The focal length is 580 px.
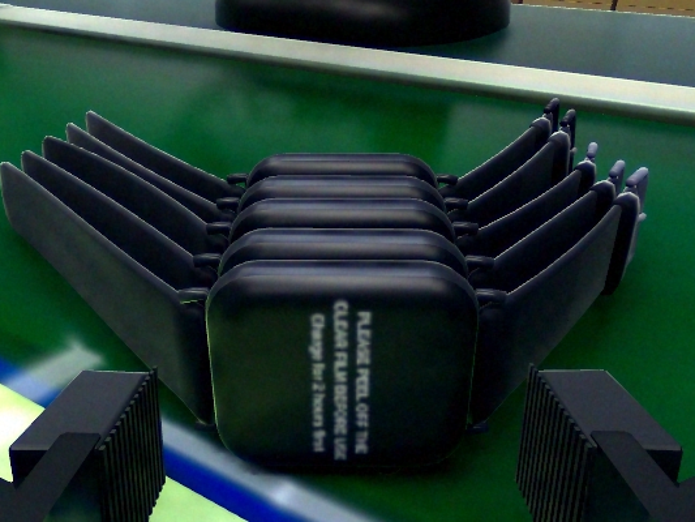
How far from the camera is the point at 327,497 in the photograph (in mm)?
98

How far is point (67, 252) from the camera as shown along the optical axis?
137 mm

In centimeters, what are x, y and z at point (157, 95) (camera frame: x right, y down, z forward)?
(-9.8, -8.5, 29.8)

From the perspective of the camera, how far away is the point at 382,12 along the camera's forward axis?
382 mm

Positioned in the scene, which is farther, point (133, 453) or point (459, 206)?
point (459, 206)

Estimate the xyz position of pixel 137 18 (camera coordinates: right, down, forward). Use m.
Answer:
(-0.175, -0.201, 0.482)

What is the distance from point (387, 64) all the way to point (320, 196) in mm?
240

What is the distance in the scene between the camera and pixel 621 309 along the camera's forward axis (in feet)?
0.472

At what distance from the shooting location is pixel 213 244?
0.110 meters

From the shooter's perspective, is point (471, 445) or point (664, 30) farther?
point (664, 30)

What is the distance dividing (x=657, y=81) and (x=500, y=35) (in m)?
0.137

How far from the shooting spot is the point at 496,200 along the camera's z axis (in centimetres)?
13.1

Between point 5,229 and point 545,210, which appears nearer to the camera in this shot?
point 545,210

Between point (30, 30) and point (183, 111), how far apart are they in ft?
0.855

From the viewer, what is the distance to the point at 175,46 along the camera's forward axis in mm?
383

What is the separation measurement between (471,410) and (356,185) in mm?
46

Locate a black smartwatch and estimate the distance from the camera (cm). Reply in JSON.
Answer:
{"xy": [374, 373], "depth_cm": 9.0}

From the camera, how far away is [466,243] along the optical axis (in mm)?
109
